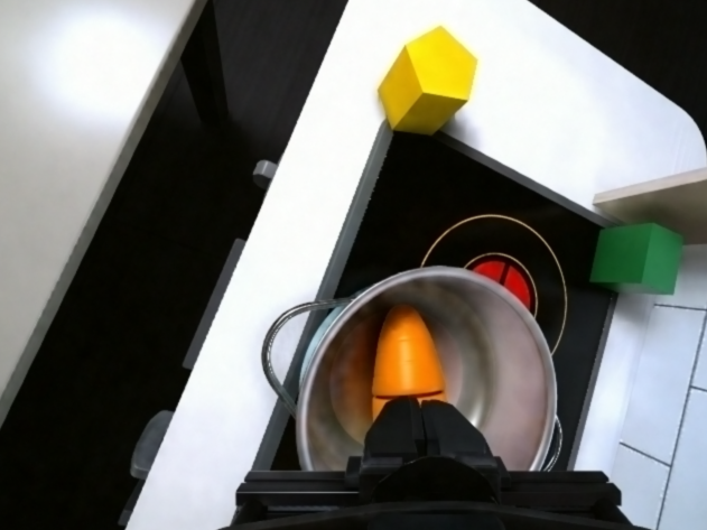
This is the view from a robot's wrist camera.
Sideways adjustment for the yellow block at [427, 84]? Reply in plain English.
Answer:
From here, 7mm right.
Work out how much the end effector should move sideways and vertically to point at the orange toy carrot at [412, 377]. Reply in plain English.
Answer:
Move 0mm left and 7mm up to align with the orange toy carrot at [412, 377].
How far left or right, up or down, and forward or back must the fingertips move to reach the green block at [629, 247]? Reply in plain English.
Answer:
Should be 136mm right, 67mm up and 101mm forward.
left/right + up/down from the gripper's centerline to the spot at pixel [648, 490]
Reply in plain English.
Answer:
Shift it 148mm right and 83mm down.
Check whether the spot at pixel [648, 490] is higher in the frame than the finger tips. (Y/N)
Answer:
N.
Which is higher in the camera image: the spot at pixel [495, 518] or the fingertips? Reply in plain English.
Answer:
In the camera image, the fingertips appear higher than the spot at pixel [495, 518].
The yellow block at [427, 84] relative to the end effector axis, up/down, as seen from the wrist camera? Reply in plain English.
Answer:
I'd say 144mm up.
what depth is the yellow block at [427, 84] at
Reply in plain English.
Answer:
192mm.
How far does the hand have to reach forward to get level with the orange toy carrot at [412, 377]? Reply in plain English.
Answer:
I'd say 38mm.
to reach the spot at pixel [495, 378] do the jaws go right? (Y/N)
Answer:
Y
